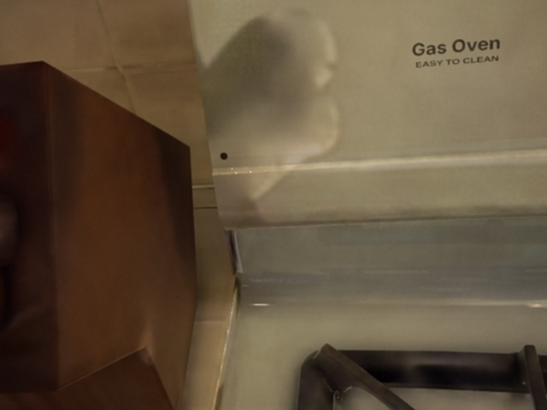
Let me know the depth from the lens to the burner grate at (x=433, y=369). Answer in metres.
0.390
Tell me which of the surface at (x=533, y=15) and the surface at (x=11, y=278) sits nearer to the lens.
surface at (x=11, y=278)
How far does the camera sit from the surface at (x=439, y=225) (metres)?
0.411
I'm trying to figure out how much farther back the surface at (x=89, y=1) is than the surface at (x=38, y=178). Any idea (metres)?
0.196
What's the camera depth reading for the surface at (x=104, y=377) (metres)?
0.350
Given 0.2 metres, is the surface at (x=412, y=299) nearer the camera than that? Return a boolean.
False
